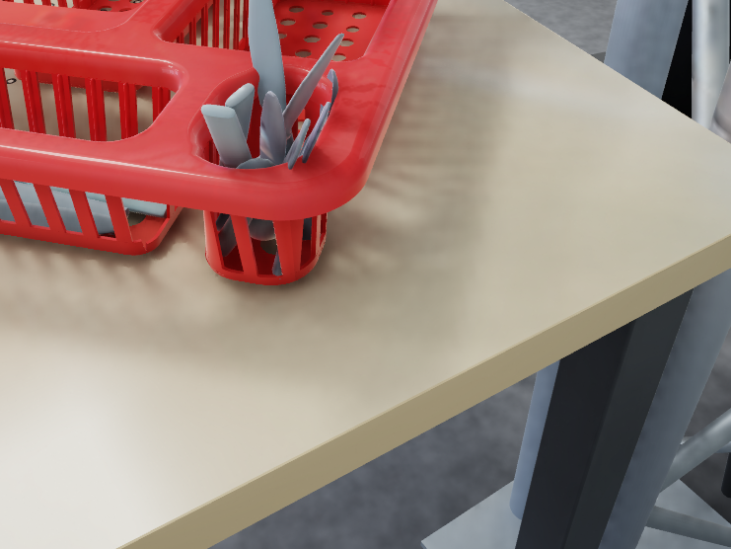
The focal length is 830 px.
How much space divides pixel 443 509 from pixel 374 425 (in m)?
0.853

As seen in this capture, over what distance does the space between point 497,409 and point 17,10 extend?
3.106 ft

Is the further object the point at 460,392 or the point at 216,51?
the point at 216,51

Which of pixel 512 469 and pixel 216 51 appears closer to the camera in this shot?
pixel 216 51

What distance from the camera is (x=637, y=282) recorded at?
0.341 meters

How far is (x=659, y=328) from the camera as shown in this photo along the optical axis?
0.425 metres

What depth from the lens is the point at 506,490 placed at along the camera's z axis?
1.111 m

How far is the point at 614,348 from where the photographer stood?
42.8 cm

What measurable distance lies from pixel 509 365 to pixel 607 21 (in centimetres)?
202.8

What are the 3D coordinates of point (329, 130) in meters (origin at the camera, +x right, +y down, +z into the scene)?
(-0.013, -0.053, 0.302)

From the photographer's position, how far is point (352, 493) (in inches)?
43.96

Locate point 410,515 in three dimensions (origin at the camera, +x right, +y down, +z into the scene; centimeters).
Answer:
(5.9, 31.5, 109.2)

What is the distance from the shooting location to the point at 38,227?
13.77 inches

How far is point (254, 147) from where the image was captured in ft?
1.160

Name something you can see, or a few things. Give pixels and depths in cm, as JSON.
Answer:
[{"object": "grey knife", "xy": [259, 14], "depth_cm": 32.7}]

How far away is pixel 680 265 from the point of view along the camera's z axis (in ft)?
1.155

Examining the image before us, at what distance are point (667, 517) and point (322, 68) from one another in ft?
1.930

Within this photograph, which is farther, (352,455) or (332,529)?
(332,529)
